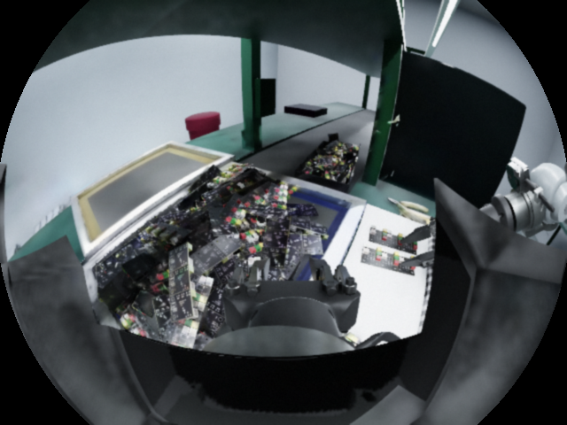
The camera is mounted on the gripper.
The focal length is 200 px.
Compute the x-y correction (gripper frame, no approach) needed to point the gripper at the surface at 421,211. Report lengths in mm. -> Move 356 millimetres to the right and 47 millimetres up.
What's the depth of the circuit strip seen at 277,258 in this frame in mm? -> About 293 millimetres from the camera.
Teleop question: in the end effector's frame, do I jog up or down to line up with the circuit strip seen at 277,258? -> For pointing at the circuit strip seen at 277,258, the required vertical shift in the gripper's own frame is down.
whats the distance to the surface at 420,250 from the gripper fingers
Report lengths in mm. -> Something like 282 millimetres.
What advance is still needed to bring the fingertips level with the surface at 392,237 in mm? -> 121 millimetres.
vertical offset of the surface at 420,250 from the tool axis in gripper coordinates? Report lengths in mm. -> The TCP, moving up or down in the gripper's own frame to center on the surface at 420,250, needs to go 24 millimetres down.
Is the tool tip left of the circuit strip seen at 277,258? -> No.
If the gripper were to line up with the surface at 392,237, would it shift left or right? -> Right, I think.
